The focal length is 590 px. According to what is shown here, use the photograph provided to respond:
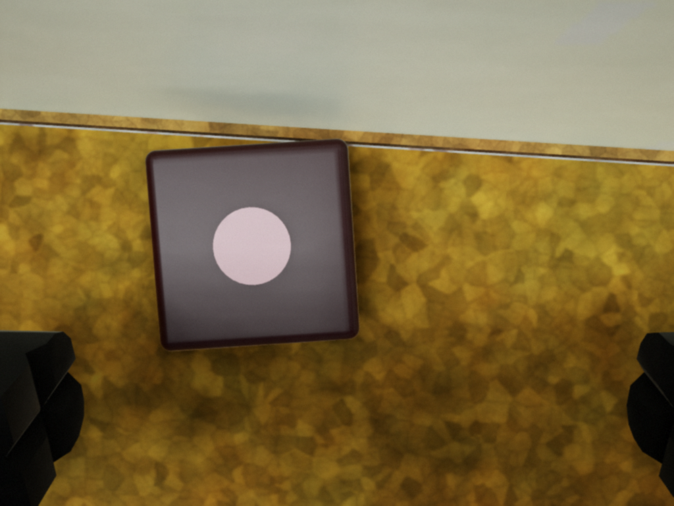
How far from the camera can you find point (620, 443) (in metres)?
0.143

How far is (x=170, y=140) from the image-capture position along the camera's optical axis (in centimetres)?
13.8

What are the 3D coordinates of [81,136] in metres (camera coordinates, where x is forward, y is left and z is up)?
(0.138, 0.060, 0.027)

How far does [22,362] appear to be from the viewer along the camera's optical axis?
7.2cm

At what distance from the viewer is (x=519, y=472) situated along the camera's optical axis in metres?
0.143

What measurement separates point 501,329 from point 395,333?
0.026 m

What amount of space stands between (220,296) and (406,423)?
2.48 inches

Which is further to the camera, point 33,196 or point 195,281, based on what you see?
point 33,196

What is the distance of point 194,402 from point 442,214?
74 mm

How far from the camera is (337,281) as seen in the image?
0.341 feet

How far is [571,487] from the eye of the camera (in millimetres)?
144

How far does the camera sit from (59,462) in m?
0.141

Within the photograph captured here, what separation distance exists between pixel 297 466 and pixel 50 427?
0.247ft

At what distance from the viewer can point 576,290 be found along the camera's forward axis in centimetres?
14.1

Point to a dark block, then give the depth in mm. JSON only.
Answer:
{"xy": [220, 282], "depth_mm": 104}

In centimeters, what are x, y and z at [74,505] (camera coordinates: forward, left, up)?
(14.2, 6.3, -6.1)

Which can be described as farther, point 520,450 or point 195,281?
point 520,450
